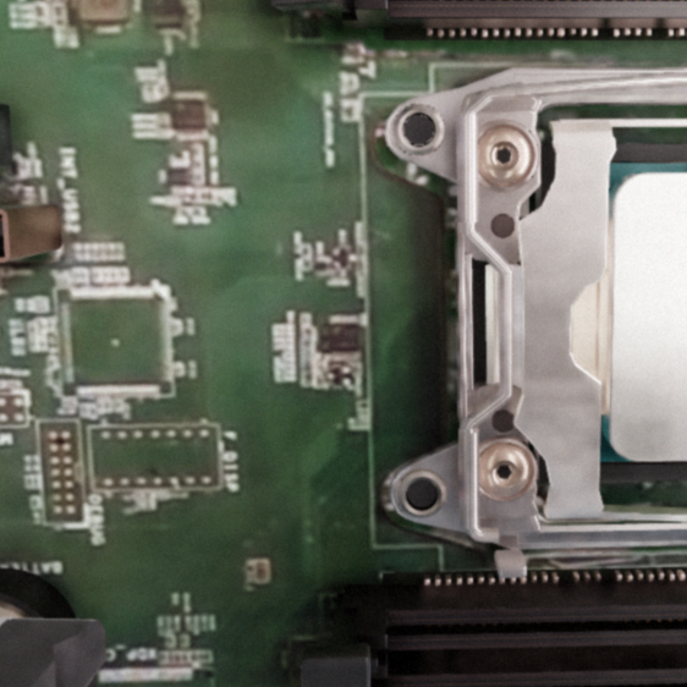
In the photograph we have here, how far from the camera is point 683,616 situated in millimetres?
108

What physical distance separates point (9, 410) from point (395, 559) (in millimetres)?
65

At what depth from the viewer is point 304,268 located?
0.106m

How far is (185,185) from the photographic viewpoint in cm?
10.5

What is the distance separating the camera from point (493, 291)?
9.9 cm

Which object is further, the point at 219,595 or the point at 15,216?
the point at 219,595

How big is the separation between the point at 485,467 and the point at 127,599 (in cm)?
6.2

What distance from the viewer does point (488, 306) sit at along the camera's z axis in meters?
0.100

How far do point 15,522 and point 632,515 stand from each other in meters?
0.096

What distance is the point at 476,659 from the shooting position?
0.116 meters

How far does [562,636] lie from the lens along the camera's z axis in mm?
110

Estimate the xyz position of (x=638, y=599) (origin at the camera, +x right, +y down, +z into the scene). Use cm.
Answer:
(4.6, 3.9, 11.0)

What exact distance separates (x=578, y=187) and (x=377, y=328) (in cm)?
3.7

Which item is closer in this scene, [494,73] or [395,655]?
[494,73]

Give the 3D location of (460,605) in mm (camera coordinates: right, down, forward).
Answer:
(19, 39, 111)

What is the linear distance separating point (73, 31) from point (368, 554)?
0.093m

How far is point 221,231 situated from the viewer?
0.106 meters

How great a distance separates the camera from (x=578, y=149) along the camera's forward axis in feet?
0.296

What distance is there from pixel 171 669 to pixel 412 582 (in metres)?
0.042

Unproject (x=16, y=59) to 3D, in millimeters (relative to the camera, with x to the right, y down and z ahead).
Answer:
(-48, -43, 102)
